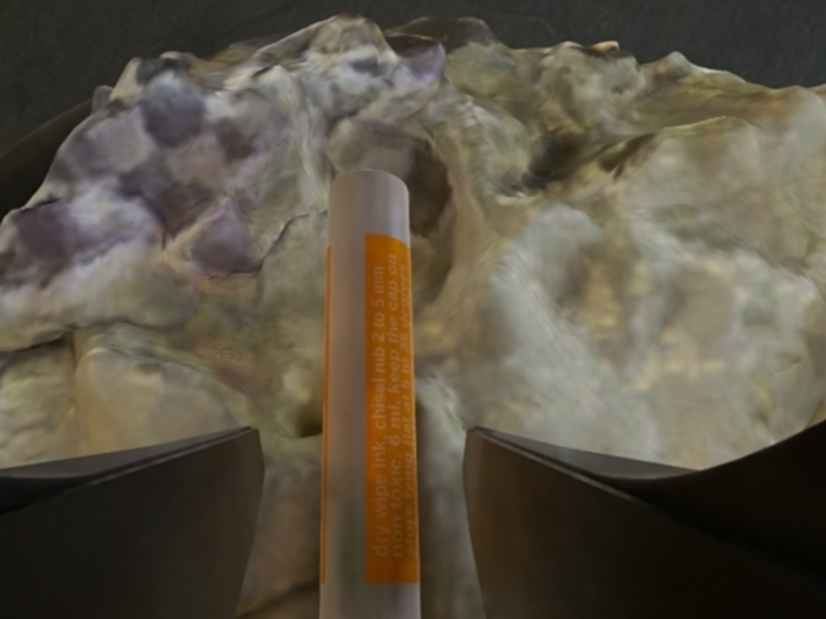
Question: Which way is the patterned cloth near (215, 151) from the fingertips, left or right, and how far (mm)?
Answer: left 42

Question: In 3D, how far are the fingertips from the spot at (294, 464) (mm)? Number only.
Answer: 22

Question: Are my fingertips within 300 mm of the spot at (452, 75)?
Answer: Yes.

Question: Fingertips to the spot at (726, 420), what's the distance (mm)? Number only.
Answer: 89

Question: What distance separates the patterned cloth near (215, 151) from the camera (mm)? Number only.
Answer: 181

